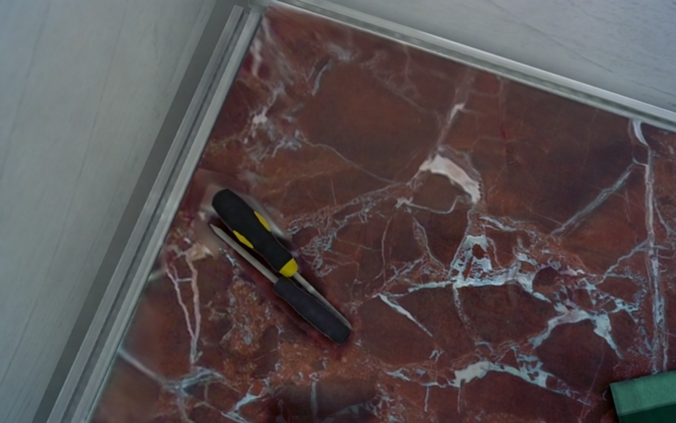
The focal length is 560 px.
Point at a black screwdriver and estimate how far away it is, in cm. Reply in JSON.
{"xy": [339, 336], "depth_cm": 47.4}
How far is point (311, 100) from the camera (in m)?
0.553
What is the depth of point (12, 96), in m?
0.328
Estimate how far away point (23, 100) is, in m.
0.340
